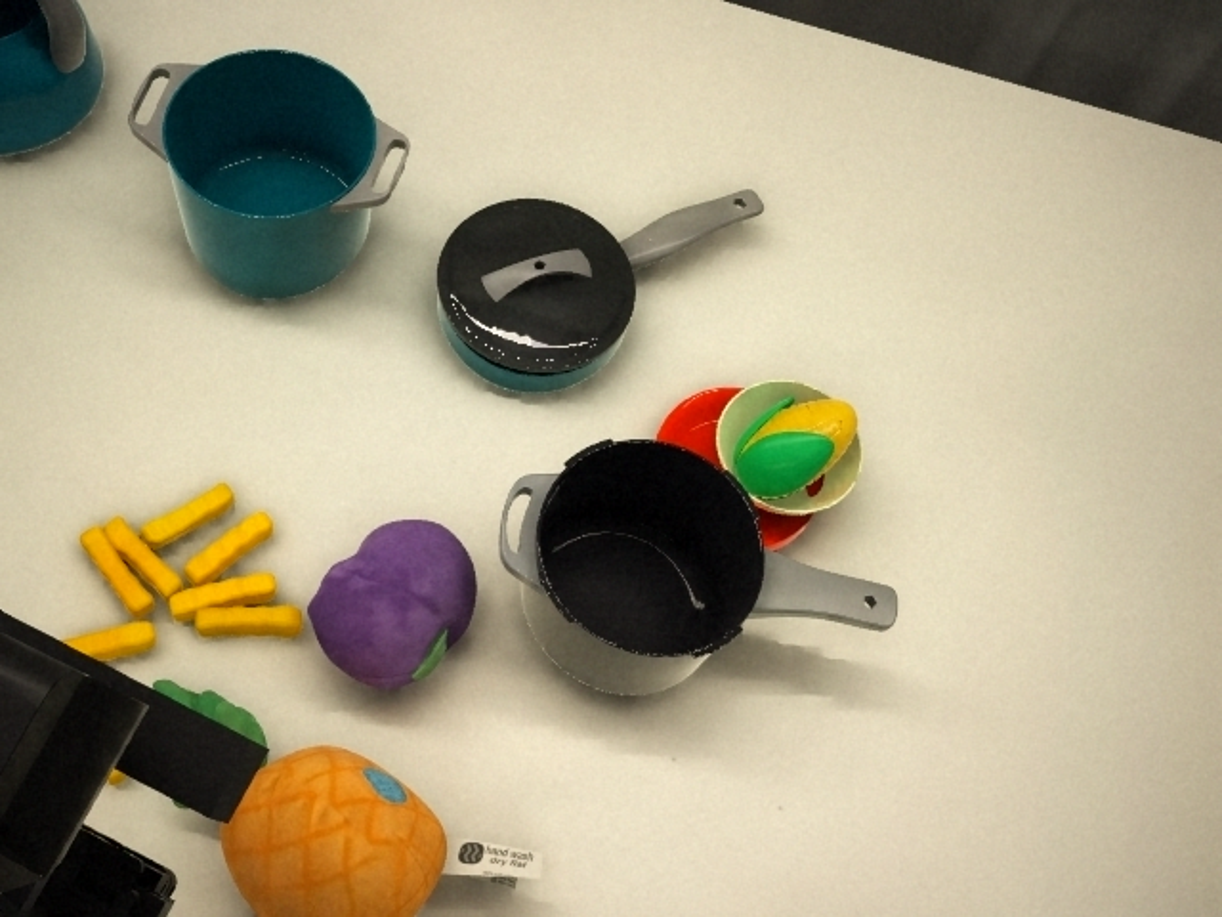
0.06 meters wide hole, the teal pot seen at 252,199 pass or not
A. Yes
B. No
B. No

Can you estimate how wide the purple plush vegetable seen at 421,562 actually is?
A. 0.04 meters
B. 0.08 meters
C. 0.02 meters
B. 0.08 meters

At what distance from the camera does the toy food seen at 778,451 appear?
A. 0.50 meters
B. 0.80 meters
B. 0.80 meters

